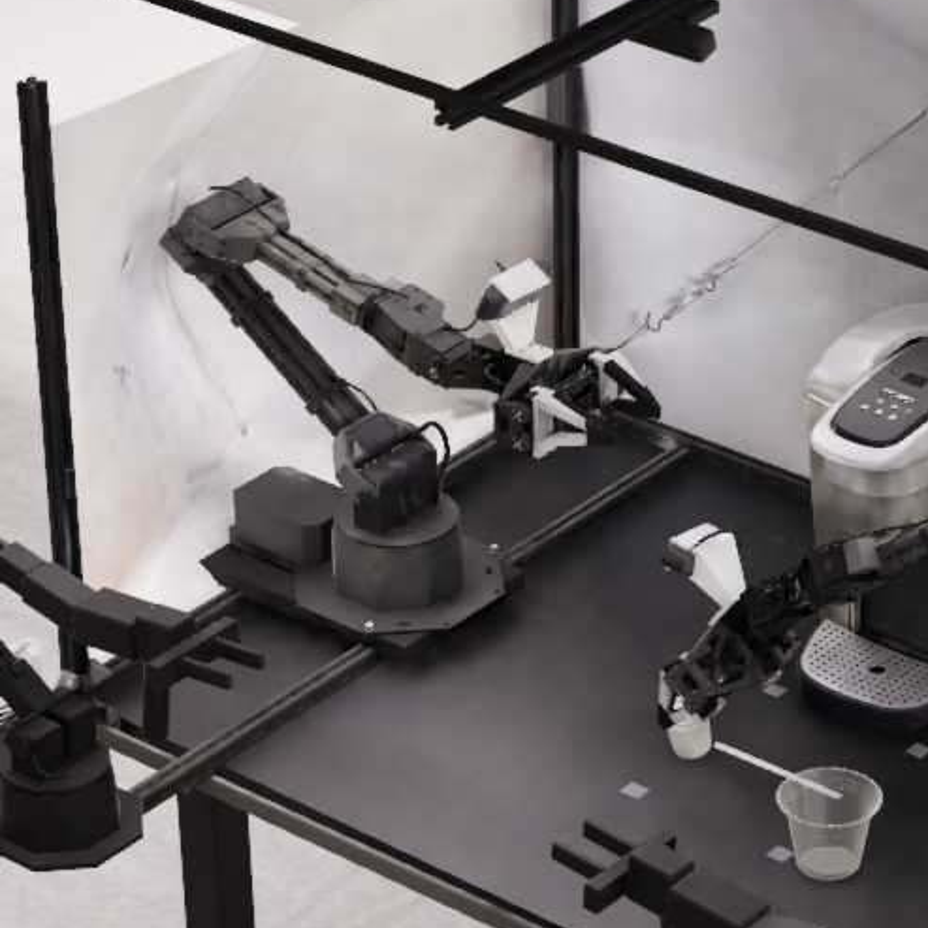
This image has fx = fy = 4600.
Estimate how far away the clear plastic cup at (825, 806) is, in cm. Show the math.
Physical size ≈ 10.1 cm
Edge pixels: (802, 871), (840, 768)
Apparent size = sqrt((840 - 802)^2 + (871 - 768)^2) = 110 px
Distance = focal length * physical size / apparent size = 4600 * 10.1 / 110 = 422.4 cm
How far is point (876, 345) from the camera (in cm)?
435.2
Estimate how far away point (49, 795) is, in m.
4.111
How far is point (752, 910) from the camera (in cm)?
361.3
